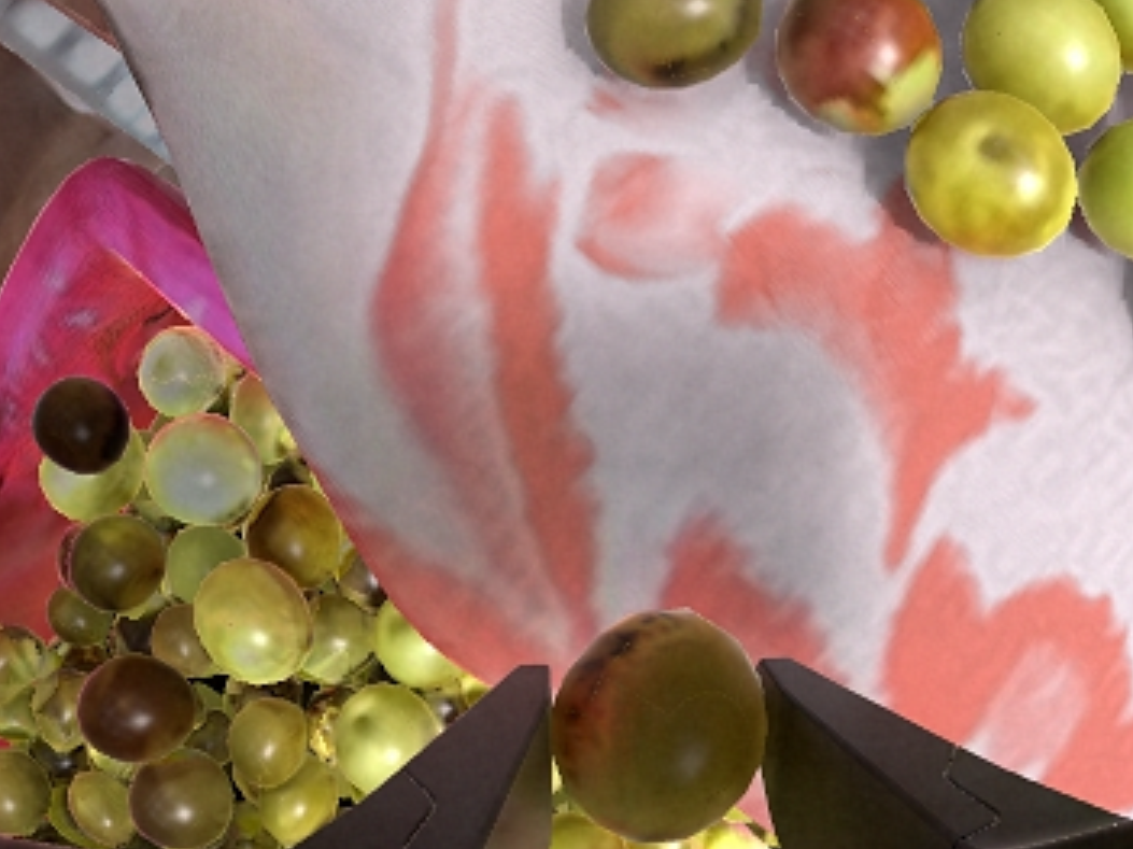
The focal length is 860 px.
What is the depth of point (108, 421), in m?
0.159
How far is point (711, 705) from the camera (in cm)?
9.1
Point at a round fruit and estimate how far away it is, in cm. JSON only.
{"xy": [634, 734], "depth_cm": 9.0}
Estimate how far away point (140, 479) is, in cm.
22.9
